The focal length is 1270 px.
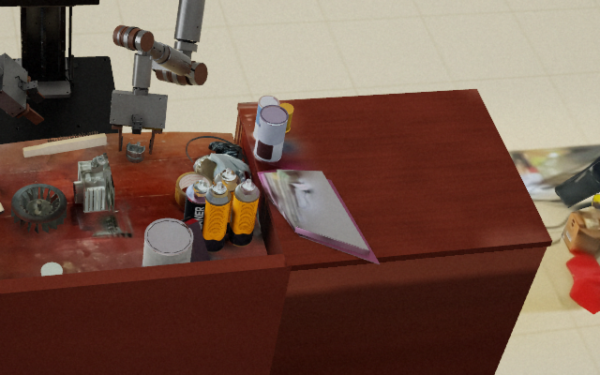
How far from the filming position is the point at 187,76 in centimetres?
352.8

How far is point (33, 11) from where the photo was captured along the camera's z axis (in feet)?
13.114

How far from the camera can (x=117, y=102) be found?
129.69 inches

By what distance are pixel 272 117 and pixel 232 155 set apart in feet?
0.866

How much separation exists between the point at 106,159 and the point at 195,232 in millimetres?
314

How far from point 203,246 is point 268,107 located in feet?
1.253

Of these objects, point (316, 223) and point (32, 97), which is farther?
point (32, 97)

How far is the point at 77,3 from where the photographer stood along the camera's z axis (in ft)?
11.976

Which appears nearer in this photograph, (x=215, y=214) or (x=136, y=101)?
(x=215, y=214)

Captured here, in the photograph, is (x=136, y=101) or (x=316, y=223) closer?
(x=316, y=223)

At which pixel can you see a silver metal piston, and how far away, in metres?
[139,153], 3.343 metres

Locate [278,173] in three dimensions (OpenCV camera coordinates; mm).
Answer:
(-52, -34, 3157)

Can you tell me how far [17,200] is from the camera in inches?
123.94

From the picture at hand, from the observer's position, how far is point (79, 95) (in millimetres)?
4200

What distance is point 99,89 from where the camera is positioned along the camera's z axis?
13.888 ft

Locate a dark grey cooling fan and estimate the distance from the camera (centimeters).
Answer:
(22, 207), 314.4 centimeters

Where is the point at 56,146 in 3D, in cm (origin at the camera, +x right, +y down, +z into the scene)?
(-63.8, -10.7, 332.7)

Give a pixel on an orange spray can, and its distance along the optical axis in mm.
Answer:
(244, 204), 3093 mm

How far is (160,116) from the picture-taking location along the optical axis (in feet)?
10.867

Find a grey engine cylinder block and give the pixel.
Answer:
(101, 194)

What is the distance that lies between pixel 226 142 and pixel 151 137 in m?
0.216
